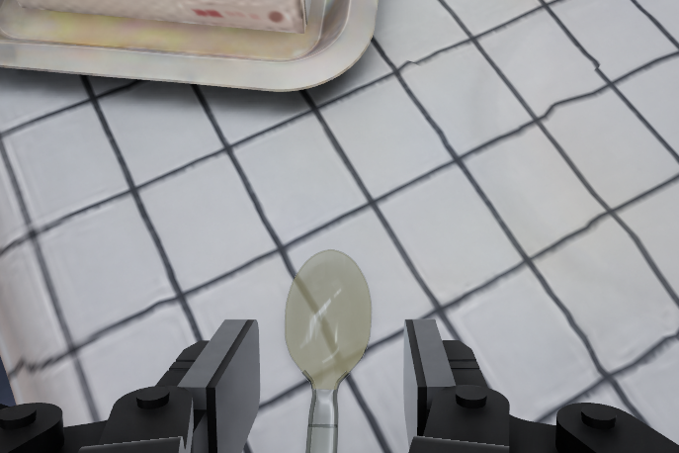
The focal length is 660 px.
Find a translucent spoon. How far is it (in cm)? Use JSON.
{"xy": [317, 306], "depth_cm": 22.6}
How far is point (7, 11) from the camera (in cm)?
28.5
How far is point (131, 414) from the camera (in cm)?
9.9
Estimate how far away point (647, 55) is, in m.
0.283
